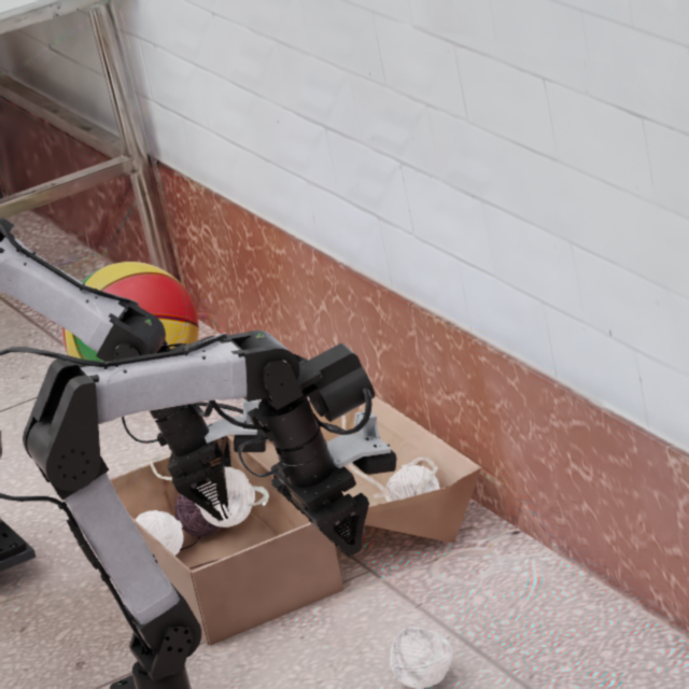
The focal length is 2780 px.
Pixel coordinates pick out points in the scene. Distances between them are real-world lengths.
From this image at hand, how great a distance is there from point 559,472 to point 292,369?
19.02 inches

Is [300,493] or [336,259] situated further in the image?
[336,259]

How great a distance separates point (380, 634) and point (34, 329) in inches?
49.98

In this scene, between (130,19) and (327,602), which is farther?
(130,19)

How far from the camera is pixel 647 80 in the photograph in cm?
294.0

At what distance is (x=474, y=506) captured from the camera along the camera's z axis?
3681 millimetres

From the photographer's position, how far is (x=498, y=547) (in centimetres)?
356.8

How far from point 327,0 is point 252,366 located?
68.2 cm

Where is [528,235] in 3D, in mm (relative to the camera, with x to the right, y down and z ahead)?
(220, -131, 3322)

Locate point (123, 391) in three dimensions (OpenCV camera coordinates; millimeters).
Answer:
(-243, 52, 3054)

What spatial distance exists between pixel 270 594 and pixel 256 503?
177 millimetres

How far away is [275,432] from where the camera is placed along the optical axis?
10.370ft

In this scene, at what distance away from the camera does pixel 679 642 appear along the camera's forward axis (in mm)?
3281

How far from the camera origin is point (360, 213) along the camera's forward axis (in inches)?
147.18

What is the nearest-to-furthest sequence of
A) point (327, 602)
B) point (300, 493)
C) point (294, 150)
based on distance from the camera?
1. point (300, 493)
2. point (327, 602)
3. point (294, 150)

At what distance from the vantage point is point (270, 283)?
409.0 cm

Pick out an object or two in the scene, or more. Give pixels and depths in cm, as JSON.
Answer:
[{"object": "white yarn ball", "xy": [415, 663], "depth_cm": 325.3}]

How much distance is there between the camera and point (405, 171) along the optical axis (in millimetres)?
3566
